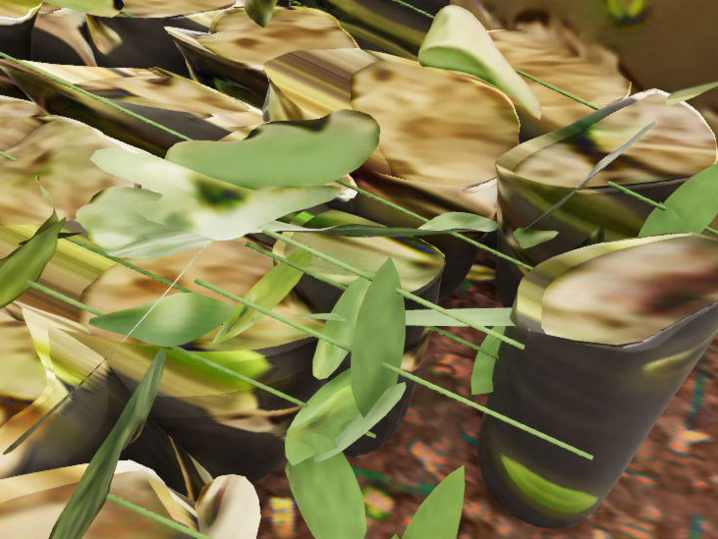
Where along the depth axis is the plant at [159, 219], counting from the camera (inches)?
9.1
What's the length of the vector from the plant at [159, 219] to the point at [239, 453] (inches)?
7.5
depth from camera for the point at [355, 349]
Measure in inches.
9.3
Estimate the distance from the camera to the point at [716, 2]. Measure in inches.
18.1
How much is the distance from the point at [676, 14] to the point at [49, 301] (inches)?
19.6
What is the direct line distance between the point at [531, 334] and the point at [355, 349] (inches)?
3.4
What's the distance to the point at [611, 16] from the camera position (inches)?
20.3
